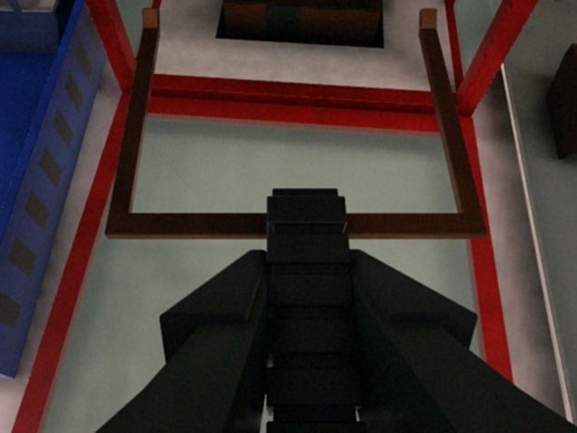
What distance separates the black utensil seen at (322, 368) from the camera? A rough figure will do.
Estimated at 7 cm.
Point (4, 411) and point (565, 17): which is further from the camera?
Point (565, 17) is deeper.
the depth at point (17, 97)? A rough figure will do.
It's about 22 cm away.
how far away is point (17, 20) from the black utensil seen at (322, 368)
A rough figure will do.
It comes to 23 cm.
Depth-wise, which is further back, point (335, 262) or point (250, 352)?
Point (335, 262), I'd say.
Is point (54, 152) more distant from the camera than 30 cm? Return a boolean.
False
